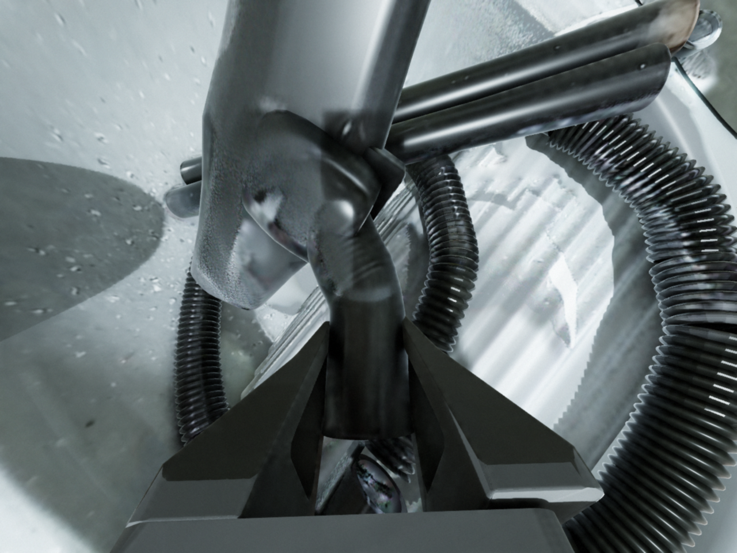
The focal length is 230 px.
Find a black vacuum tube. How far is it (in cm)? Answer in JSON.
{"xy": [419, 141], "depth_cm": 18.1}
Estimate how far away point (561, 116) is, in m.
0.160
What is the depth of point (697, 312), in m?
0.140
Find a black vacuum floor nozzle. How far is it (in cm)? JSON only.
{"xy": [327, 190], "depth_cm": 9.8}
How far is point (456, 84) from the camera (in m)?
0.177
